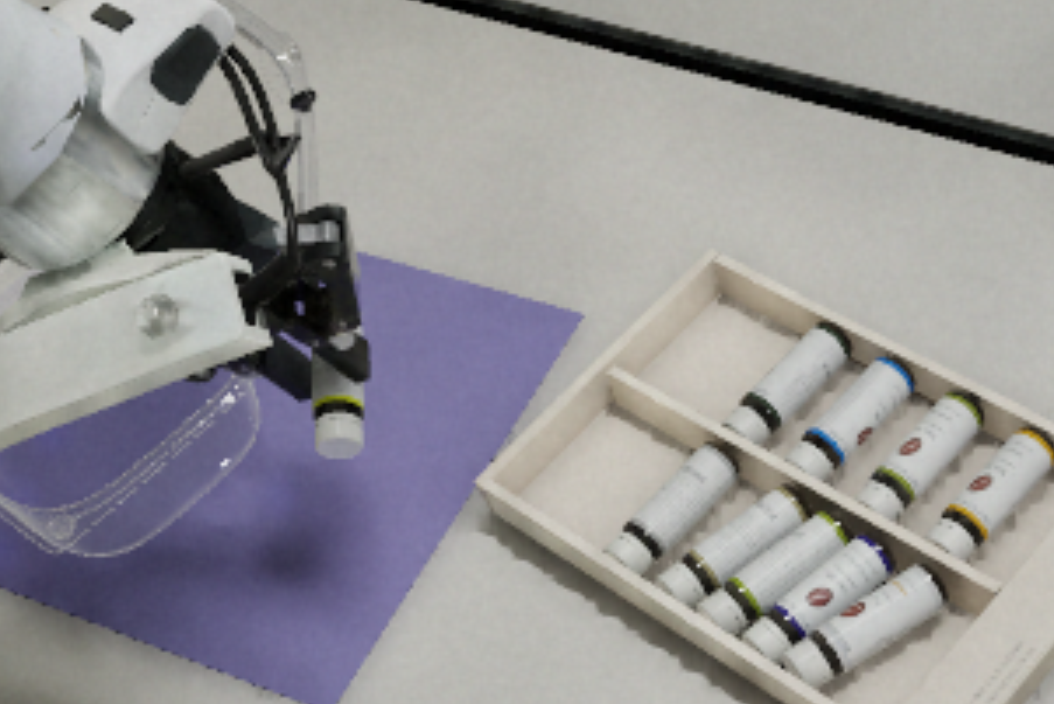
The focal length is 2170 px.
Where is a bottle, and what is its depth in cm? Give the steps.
Pixel: (768, 572)
Edges: (738, 603), (840, 518)
Span in the image = √((840 - 738)² + (603 - 518)²) = 133 px
Physical span ≈ 6.2 cm
Distance from the camera = focal length · physical span / span in the image = 2170 · 6.2 / 133 = 101.2 cm
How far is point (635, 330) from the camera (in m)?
1.094
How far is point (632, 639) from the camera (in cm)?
101.5
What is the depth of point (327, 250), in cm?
90.3
